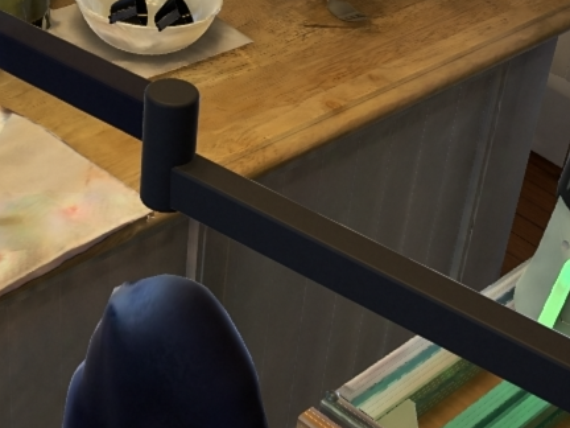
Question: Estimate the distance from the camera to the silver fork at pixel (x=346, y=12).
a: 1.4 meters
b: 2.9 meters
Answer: a

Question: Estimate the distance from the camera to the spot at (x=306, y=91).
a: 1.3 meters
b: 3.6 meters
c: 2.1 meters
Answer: a

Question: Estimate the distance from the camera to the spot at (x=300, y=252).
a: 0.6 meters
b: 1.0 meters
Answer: a

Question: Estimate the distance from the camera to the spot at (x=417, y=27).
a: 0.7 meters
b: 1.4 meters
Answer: b

